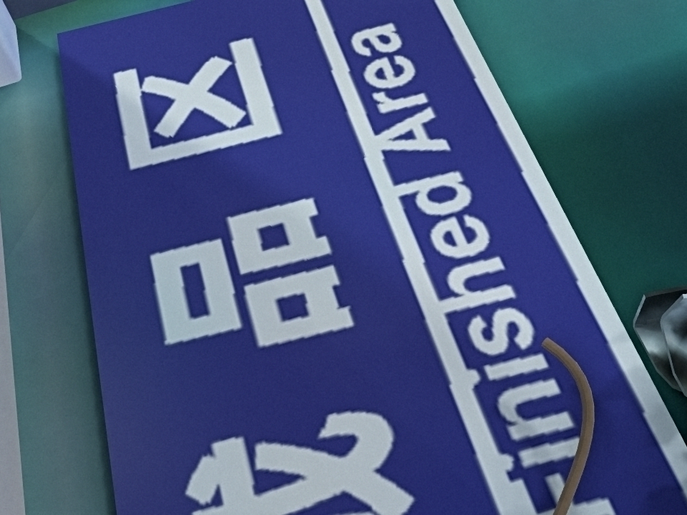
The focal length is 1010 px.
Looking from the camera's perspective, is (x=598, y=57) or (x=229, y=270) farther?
(x=598, y=57)

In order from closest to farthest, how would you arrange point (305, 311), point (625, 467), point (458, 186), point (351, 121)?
point (625, 467)
point (305, 311)
point (458, 186)
point (351, 121)

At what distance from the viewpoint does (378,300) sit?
308 millimetres

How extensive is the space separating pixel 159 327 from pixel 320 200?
0.222 ft

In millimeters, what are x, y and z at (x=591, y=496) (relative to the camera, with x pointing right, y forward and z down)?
(64, 263, 61)

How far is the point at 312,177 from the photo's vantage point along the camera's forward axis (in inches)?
13.44

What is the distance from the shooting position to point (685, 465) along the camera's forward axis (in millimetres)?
265

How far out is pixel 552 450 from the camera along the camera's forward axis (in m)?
0.272

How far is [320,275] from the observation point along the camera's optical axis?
31.7 centimetres

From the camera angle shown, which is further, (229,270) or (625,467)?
(229,270)

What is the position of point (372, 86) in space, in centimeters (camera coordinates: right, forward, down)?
(1.0, 36.3, -6.1)

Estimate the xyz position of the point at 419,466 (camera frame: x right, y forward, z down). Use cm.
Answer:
(2.1, 27.5, 5.7)

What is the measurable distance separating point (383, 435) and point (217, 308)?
6.9 cm

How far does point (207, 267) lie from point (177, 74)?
94 millimetres

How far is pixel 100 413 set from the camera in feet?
0.990

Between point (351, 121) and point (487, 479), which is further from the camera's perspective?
point (351, 121)

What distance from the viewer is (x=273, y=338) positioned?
0.306m

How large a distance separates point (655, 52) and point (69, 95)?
21.5 cm

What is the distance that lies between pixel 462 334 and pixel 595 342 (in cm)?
3.7

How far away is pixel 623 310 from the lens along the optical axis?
0.297 meters

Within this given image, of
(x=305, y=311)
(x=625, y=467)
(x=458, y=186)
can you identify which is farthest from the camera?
(x=458, y=186)

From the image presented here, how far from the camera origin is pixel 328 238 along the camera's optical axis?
0.325m
